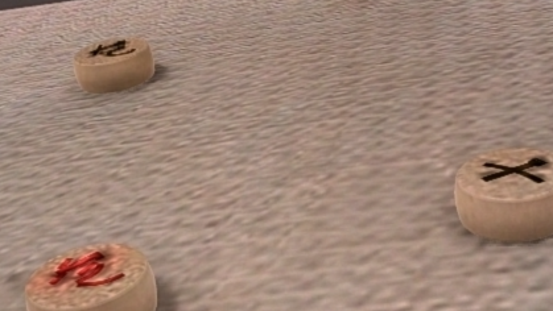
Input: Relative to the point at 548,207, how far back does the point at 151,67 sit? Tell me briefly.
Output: It's 129 mm deeper.
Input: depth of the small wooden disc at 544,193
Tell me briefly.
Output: The depth is 208 mm.
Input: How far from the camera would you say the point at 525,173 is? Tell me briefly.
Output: Maybe 216 mm.
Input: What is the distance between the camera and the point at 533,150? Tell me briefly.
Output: 225 mm from the camera.
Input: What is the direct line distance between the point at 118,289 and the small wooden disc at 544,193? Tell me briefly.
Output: Looks like 86 mm.
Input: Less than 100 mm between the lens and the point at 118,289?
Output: nope
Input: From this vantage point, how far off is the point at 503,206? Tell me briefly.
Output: It's 209 mm away.
